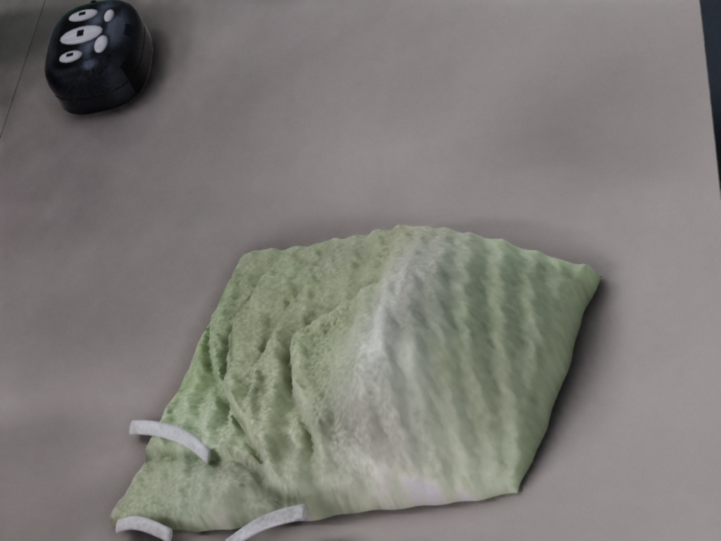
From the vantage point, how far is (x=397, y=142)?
74.5cm

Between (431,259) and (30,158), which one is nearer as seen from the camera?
(431,259)

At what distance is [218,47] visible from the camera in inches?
32.57

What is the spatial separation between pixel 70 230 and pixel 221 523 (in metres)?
0.211

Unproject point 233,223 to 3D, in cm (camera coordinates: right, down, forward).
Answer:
(-6.3, -2.3, 74.2)

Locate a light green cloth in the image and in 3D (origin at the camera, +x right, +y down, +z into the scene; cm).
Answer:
(410, 359), at (1.9, 3.5, 59.0)

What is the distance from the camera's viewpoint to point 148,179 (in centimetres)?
77.8

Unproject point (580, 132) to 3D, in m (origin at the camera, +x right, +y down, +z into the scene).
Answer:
(0.105, -0.065, 0.715)

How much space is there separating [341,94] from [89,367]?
0.192m

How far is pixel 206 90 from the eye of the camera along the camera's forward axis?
2.652 feet

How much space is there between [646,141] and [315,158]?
165 millimetres

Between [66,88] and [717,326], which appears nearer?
[717,326]

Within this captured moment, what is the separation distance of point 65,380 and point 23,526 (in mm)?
77

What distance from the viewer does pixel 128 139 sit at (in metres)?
0.802

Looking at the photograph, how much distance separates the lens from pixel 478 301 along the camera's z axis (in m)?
0.609

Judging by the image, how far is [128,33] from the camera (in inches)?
32.06

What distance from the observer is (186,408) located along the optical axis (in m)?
0.660

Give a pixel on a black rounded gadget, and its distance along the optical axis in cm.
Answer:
[99,60], 80.3 cm

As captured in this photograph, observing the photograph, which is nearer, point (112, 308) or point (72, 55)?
point (112, 308)
